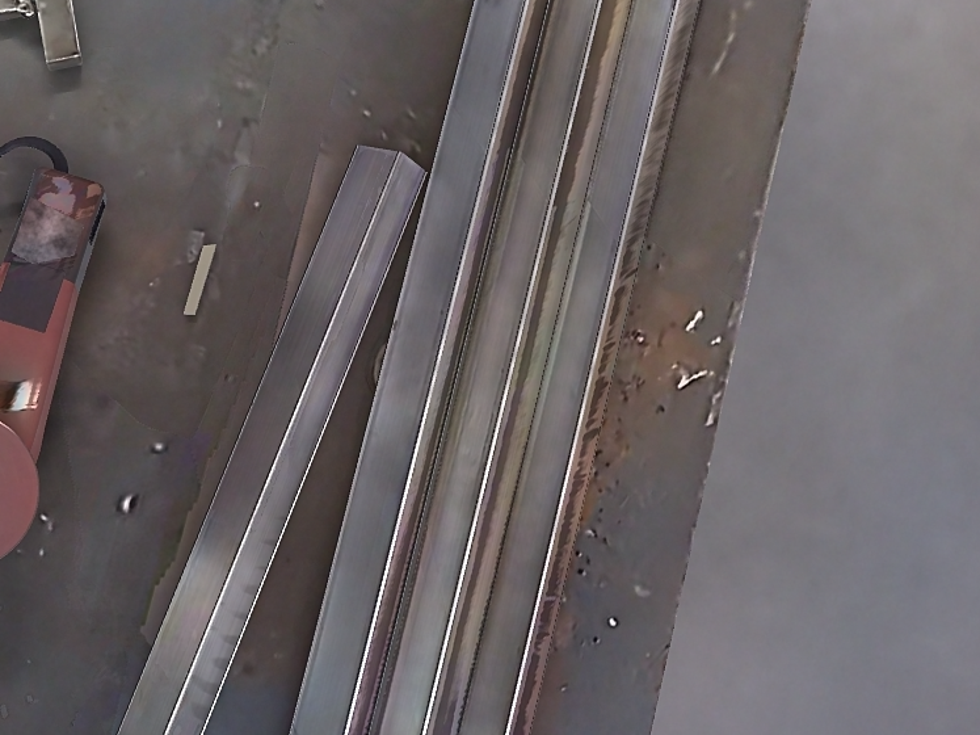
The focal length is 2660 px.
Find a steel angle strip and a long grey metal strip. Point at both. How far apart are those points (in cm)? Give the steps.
Steel angle strip: pixel (546, 488), depth: about 186.4 cm
Long grey metal strip: pixel (379, 176), depth: about 189.1 cm
Difference across the image: about 25.0 cm
Depth difference = 189.1 - 186.4 = 2.7 cm
Total distance = sqrt(difference across the image^2 + depth difference^2) = sqrt(25.0^2 + 2.7^2) = 25.1 cm
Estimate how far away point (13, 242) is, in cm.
181.1
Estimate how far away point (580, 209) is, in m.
1.919
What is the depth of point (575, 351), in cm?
188.9
